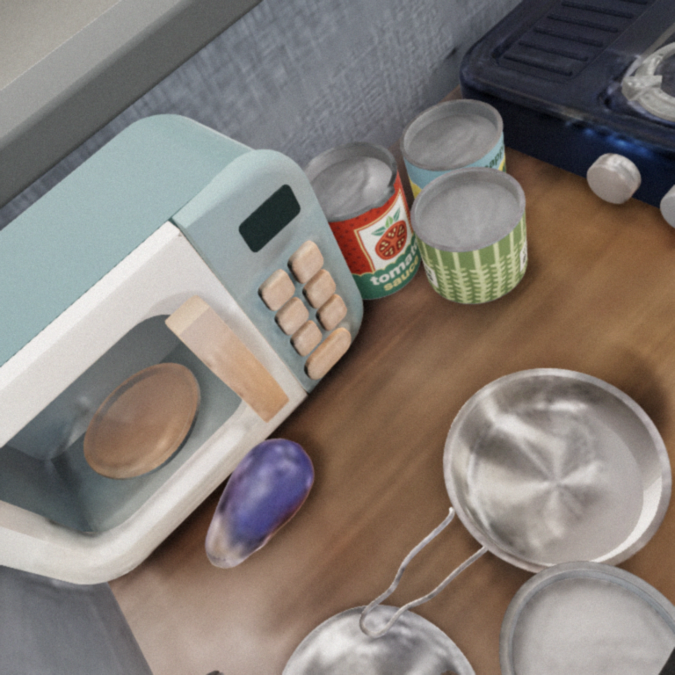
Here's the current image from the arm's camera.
to reach the silver metal saucepan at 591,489 do the jaws go right?
=> yes
to reach the point at 449,357 do the jaws go right?
=> yes
to reach the purple toy eggplant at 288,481 do the jaws go right?
=> no
